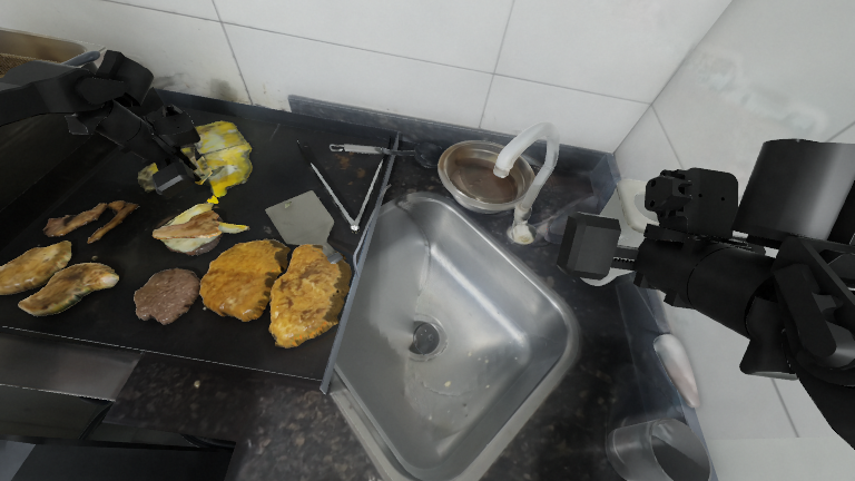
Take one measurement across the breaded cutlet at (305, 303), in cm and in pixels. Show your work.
Real span ~ 16.8 cm
Endpoints: (290, 347), (323, 252)
Apparent span = sqrt((323 - 290)**2 + (347 - 252)**2) = 101 px
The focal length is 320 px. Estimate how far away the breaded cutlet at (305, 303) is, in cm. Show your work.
Distance = focal length * real span / apparent span = 320 * 16.8 / 101 = 53.2 cm
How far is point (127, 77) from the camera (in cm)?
52.1
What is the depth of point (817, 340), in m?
0.154
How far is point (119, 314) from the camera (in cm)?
52.7
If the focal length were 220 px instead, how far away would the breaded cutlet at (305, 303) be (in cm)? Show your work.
Distance = focal length * real span / apparent span = 220 * 16.8 / 101 = 36.6 cm
